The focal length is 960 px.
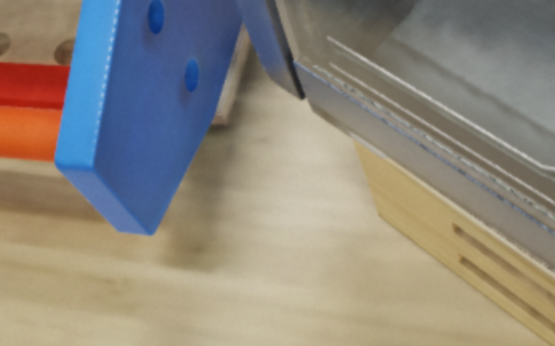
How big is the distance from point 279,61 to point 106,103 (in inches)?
2.33

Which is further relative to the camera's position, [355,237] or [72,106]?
[355,237]

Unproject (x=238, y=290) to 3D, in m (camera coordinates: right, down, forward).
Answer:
(-0.015, 0.047, 0.380)

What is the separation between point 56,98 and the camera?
437 mm

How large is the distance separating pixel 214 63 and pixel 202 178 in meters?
0.05

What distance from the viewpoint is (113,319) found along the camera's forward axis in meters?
0.39

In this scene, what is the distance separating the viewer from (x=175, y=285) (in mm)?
387

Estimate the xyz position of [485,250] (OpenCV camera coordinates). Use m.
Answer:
(0.069, 0.026, 0.318)

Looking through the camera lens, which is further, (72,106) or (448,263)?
(448,263)

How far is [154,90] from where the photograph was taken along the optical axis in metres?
0.35

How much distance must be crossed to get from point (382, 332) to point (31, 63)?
0.21 m

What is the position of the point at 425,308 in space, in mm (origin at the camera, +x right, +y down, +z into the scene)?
(56, 51, 357)

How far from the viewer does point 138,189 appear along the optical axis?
0.35 metres

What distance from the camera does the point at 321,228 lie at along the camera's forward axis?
1.259ft

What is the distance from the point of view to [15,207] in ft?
1.40

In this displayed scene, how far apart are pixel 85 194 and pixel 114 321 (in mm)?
71

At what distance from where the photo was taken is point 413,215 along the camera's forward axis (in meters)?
0.34

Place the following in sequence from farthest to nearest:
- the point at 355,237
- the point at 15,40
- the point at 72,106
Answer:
1. the point at 15,40
2. the point at 355,237
3. the point at 72,106

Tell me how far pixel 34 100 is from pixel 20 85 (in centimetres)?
1.2

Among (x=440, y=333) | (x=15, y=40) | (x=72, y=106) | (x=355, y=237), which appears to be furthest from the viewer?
(x=15, y=40)

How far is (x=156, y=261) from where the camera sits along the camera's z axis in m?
0.40

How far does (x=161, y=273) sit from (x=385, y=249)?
0.09 meters

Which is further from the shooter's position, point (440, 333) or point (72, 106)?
point (440, 333)
